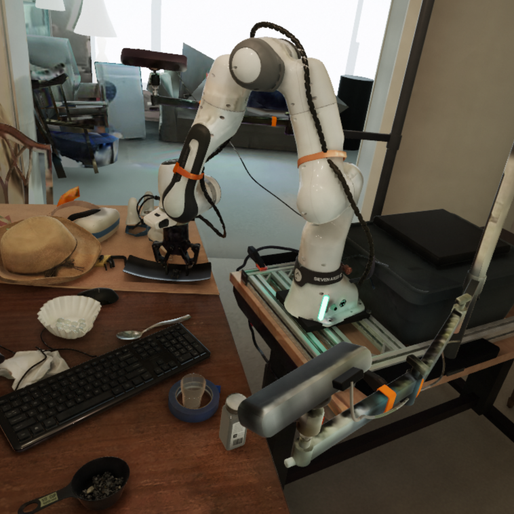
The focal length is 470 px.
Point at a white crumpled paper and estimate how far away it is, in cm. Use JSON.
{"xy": [29, 357], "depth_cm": 103.9}
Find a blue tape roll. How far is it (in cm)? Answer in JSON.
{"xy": [188, 413], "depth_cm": 96.4}
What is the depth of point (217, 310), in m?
1.338
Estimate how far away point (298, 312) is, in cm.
121.2
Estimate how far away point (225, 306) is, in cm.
268.6
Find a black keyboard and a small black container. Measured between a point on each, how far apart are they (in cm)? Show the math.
Black keyboard: pixel (19, 411), depth ≈ 91.4 cm
Small black container: pixel (116, 465), depth ≈ 83.7 cm
Gap in the image plane ≈ 22.8 cm
Depth gap = 91.4 - 83.7 = 7.7 cm
Total distance = sqrt(gap in the image plane^2 + depth gap^2) = sqrt(22.8^2 + 7.7^2) = 24.1 cm
